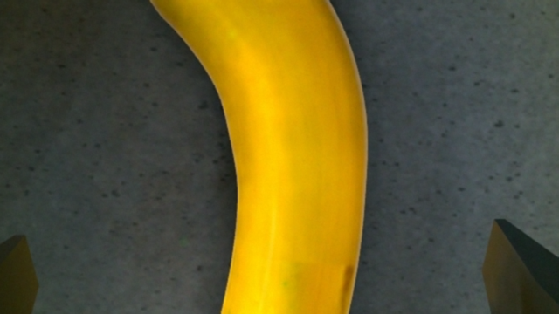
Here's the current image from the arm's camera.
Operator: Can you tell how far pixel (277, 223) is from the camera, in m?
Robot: ~0.171 metres
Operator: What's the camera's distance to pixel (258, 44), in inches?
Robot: ~6.5 inches
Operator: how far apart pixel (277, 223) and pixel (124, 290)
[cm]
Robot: ~6.7 centimetres
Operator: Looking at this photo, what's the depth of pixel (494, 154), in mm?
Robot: ~209 millimetres
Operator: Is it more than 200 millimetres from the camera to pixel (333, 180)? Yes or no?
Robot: No
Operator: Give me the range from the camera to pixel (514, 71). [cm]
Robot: ~20.8 centimetres
